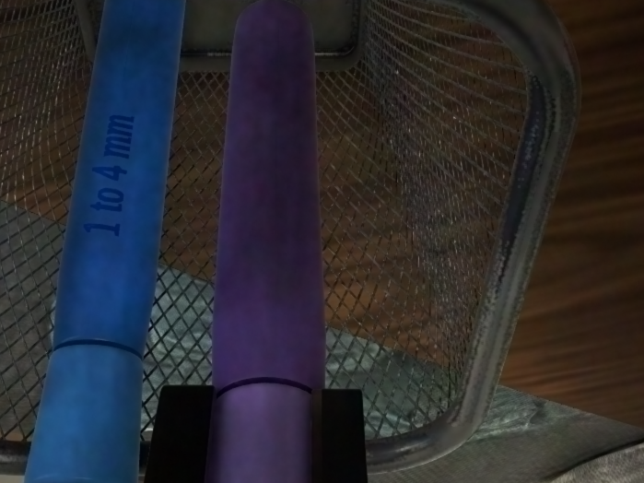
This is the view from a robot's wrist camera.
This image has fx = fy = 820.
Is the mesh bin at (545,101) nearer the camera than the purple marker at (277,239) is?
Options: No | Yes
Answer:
Yes
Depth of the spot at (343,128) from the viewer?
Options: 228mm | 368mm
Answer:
228mm
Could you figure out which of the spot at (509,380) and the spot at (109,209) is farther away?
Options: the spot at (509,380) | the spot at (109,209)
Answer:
the spot at (509,380)
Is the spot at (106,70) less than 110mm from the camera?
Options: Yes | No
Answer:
No
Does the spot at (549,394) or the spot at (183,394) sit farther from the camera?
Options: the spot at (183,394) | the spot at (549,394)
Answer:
the spot at (549,394)
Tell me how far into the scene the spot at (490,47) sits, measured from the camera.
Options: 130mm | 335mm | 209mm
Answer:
209mm
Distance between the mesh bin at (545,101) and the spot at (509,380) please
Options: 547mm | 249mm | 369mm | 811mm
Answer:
249mm
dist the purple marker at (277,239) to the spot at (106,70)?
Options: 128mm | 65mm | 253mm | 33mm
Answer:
65mm
